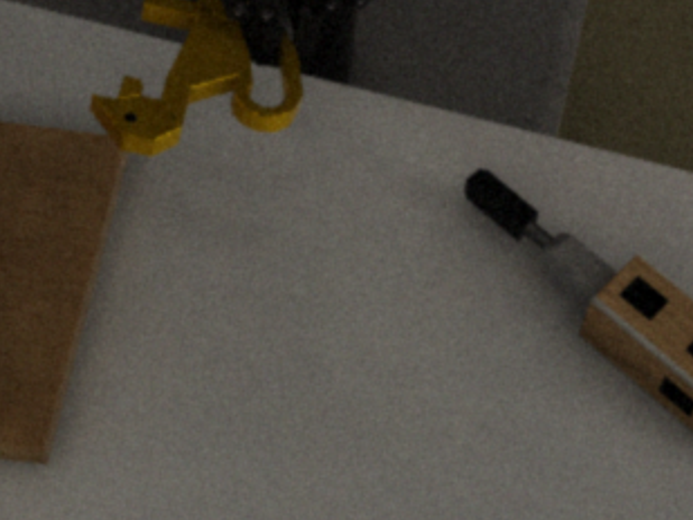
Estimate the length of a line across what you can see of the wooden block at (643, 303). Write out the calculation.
True span ≈ 3.8 cm
Endpoints: (601, 355), (668, 274)
Span in pixels = √((668 − 601)² + (355 − 274)²) = 105 px
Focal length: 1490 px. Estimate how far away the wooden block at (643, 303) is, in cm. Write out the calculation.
Depth = focal length × true span / span in pixels = 1490 × 3.8 / 105 = 53.9 cm
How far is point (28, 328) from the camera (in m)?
0.50
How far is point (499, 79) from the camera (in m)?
1.23
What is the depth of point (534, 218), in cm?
55.2
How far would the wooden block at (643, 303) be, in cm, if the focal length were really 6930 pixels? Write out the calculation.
Depth = focal length × true span / span in pixels = 6930 × 3.8 / 105 = 250.8 cm
